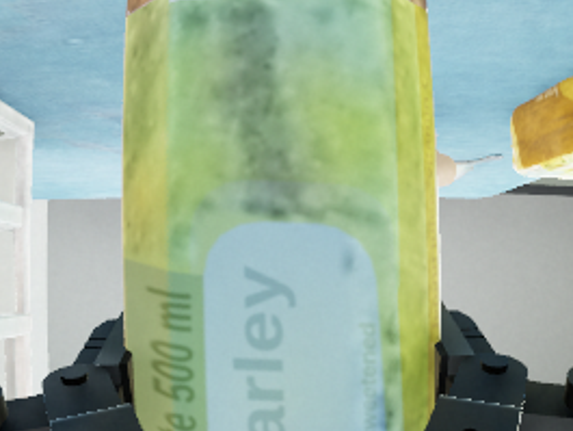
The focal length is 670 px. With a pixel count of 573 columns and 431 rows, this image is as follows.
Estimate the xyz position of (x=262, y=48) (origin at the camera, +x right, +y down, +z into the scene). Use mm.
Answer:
(-4, -29, 117)

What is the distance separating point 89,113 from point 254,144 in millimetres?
321

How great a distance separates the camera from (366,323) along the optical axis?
0.368ft

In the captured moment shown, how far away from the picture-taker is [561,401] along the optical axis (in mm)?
107

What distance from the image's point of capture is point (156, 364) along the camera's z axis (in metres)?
0.115

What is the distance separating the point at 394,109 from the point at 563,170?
27.5 centimetres

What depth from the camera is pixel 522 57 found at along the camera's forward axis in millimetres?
300

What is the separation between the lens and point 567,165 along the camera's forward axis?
33.9 cm

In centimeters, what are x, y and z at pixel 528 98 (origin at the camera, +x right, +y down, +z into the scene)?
(13.9, -7.0, 37.0)

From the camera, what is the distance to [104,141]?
1.622 ft

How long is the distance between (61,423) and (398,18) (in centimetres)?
9.1

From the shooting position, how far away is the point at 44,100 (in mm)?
372

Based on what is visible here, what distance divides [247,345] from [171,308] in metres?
0.014

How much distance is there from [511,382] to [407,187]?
39mm

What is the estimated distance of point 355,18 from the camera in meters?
0.117

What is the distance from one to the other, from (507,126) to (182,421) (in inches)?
15.15

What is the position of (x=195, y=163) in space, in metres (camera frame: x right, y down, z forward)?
(-0.015, -0.009, 0.115)

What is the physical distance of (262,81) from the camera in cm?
11.6
